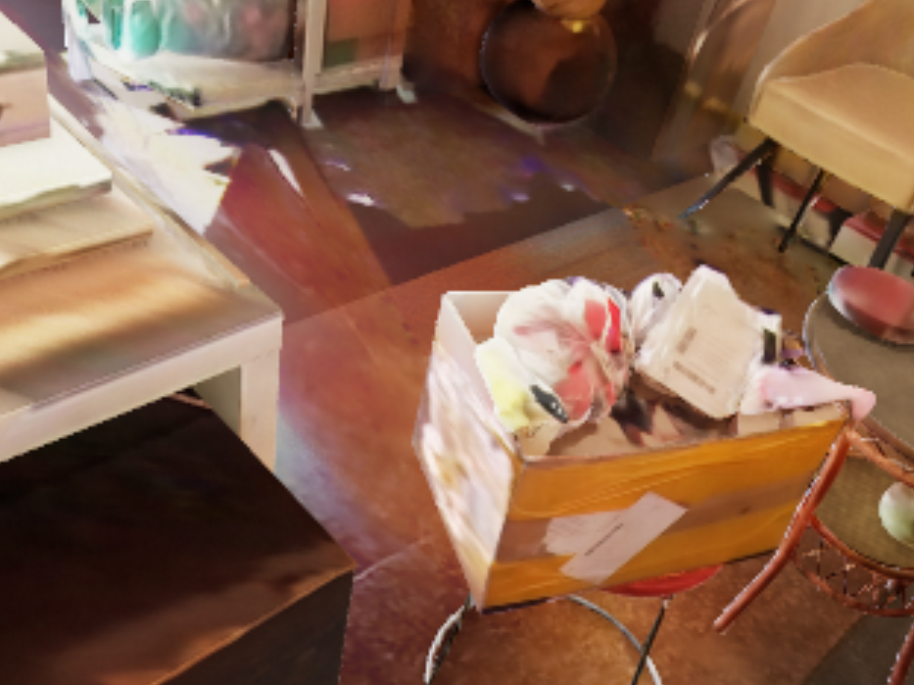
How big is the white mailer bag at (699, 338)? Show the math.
True span ≈ 11.3 cm
Edge pixels: (667, 314), (751, 377)
Span in pixels = √((751 - 667)² + (377 - 314)²) = 105 px
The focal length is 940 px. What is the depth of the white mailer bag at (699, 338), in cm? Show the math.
Distance from the camera = focal length · true span / span in pixels = 940 · 11.3 / 105 = 101.2 cm
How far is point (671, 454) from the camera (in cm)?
88.6
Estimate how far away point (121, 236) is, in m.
0.815
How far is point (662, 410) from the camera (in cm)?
100.5
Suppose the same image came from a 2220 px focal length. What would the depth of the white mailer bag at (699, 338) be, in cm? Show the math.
Distance from the camera = focal length · true span / span in pixels = 2220 · 11.3 / 105 = 238.9 cm
